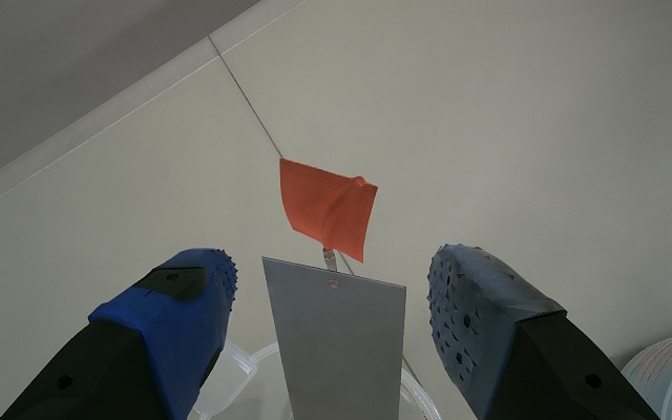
dist the metal plate near (355, 327) to the spot at (533, 244) ... 5.5 inches.
additional distance the spot at (29, 247) beyond the metal plate near (355, 327) ... 6.1 inches.
straight-line distance the spot at (6, 249) to the spot at (121, 13) ... 10.1 inches.
the spot at (590, 334) distance from viewpoint ... 9.7 inches.
the spot at (420, 191) vs the spot at (121, 13) nearer ... The spot at (420, 191).
the spot at (6, 249) range from camera ... 12.5 inches.
